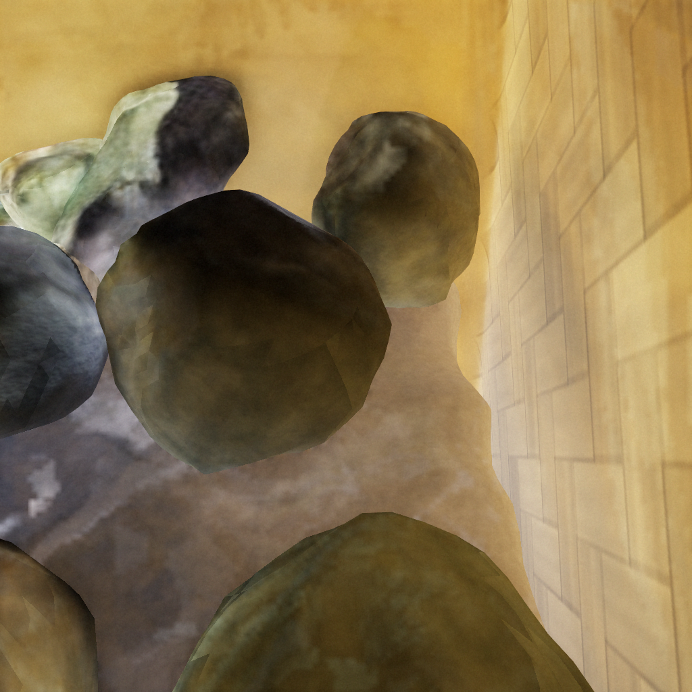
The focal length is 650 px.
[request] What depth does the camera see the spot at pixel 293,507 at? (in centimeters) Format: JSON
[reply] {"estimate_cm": 16.6}
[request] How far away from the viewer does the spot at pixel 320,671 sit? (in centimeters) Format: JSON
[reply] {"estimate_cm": 6.5}
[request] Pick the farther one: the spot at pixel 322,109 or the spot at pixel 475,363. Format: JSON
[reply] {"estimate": "spot at pixel 475,363"}
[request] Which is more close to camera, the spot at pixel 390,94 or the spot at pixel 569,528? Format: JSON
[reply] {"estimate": "spot at pixel 569,528"}
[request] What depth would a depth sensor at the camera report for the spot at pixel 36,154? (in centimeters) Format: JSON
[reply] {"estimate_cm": 20.6}
